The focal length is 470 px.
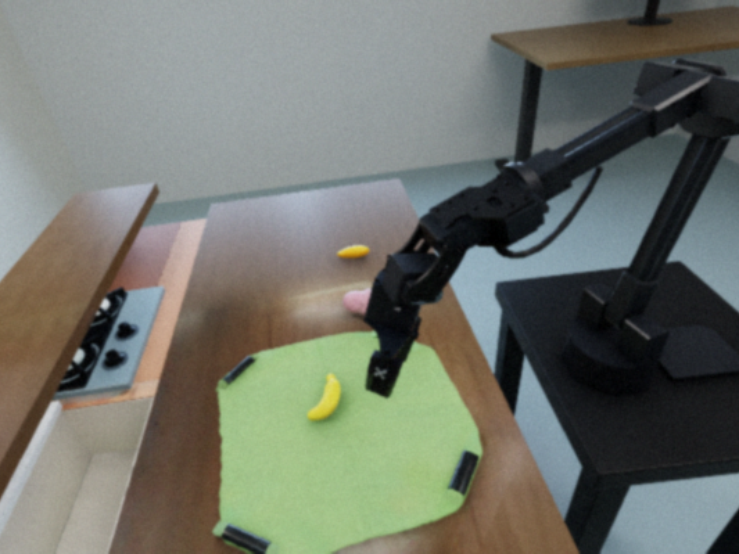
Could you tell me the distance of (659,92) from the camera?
0.407 m

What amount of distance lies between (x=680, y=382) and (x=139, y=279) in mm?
907

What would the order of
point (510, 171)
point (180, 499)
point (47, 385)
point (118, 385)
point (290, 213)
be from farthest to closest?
point (290, 213) → point (118, 385) → point (47, 385) → point (180, 499) → point (510, 171)

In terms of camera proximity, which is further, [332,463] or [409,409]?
[409,409]

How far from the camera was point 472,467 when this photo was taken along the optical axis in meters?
0.513

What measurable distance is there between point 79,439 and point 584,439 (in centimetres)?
70.0

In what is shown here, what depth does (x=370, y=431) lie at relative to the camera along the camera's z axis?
1.855 feet

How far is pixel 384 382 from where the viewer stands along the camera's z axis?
454 millimetres

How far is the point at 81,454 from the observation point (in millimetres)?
696

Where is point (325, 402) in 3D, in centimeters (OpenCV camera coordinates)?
(-5.5, 15.5, 58.0)

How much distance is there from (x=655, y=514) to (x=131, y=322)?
50.52 inches

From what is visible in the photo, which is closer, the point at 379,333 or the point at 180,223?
the point at 379,333

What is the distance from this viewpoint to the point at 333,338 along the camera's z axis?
70.1cm

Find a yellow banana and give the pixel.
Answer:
(318, 412)

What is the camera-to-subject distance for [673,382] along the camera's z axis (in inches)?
22.91

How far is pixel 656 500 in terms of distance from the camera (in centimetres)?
121.3

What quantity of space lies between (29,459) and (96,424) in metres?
0.107

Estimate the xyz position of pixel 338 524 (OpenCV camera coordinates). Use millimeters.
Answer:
(-31, 252, 478)
